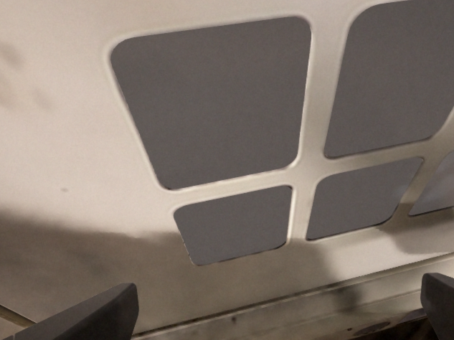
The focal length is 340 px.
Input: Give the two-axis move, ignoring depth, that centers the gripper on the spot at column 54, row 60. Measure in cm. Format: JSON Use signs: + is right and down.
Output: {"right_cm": -7.7, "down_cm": -7.2}
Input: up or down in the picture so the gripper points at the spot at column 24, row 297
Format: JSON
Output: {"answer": "down"}
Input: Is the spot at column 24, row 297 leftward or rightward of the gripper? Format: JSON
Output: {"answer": "left"}
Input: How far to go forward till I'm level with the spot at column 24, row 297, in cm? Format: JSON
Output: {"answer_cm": 13.1}
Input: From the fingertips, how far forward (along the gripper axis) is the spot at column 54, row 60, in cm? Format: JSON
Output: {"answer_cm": 3.4}
